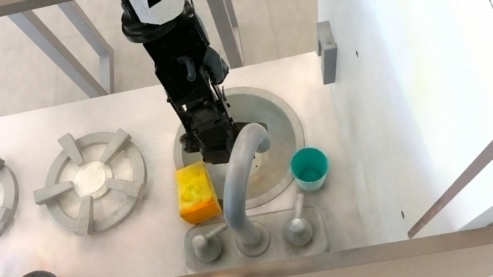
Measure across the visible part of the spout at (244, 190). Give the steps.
Real size ≈ 10.8 cm
Edges: (240, 237), (252, 123)
Size in pixels = √((252 - 240)² + (237 - 123)²) = 115 px
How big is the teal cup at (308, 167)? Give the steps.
Real size ≈ 4.0 cm
Edges: (290, 160), (326, 175)
Size in pixels = √((326 - 290)² + (175 - 160)²) = 39 px
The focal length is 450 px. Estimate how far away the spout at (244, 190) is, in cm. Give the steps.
Distance = focal length × real size / size in pixels = 450 × 10.8 / 115 = 42.3 cm
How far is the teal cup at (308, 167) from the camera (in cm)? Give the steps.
Distance = focal length × real size / size in pixels = 450 × 4.0 / 39 = 46.2 cm
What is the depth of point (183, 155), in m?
0.564
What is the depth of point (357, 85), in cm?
36.6
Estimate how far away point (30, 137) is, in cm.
60.5
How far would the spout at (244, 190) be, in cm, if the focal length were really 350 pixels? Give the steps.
Distance = focal length × real size / size in pixels = 350 × 10.8 / 115 = 32.9 cm
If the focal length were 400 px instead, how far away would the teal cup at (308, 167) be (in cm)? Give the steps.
Distance = focal length × real size / size in pixels = 400 × 4.0 / 39 = 41.0 cm
